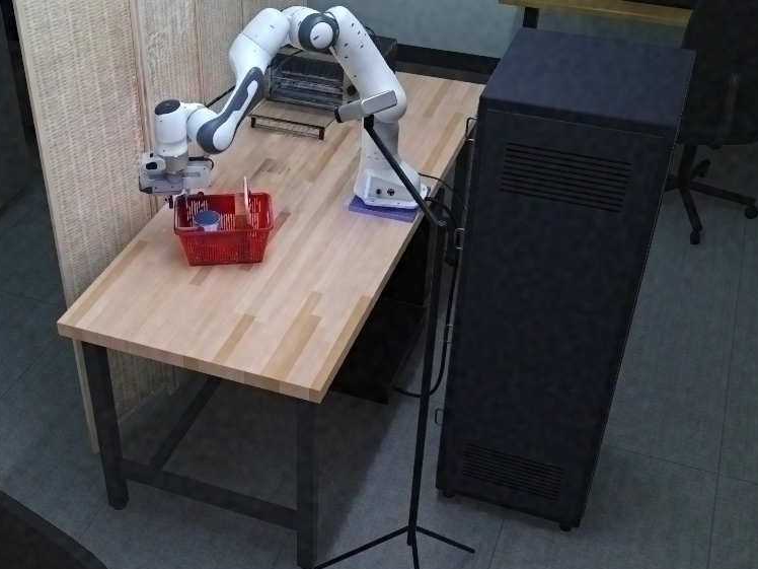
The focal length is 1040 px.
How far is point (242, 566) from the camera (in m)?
3.124
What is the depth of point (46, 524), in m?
1.815
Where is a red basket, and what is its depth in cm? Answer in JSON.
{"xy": [223, 208], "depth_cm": 306.4}
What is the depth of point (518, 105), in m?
2.427
